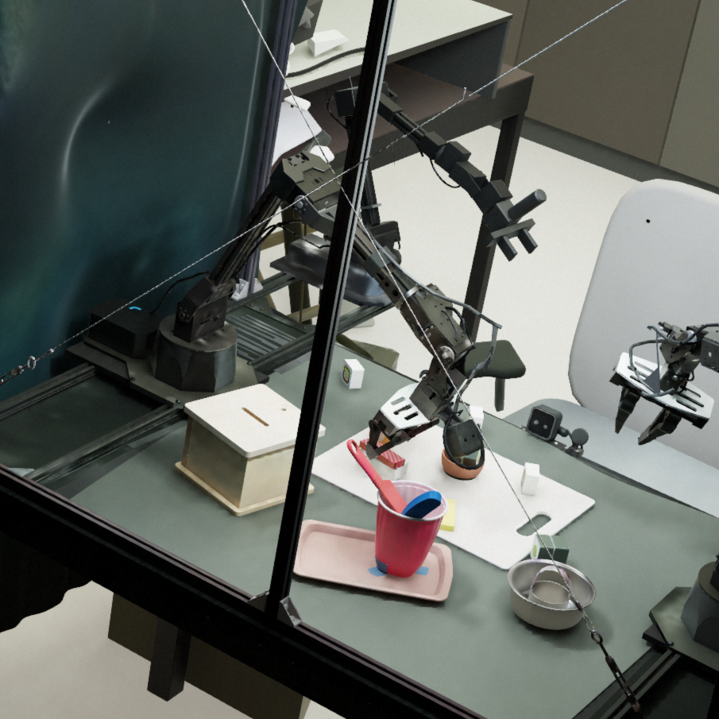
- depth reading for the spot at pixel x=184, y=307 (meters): 2.98
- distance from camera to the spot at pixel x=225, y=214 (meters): 3.30
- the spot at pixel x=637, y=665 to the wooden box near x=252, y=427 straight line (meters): 0.64
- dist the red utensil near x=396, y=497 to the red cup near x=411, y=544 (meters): 0.07
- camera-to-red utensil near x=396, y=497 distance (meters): 2.70
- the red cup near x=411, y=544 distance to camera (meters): 2.66
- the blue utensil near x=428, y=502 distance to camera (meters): 2.61
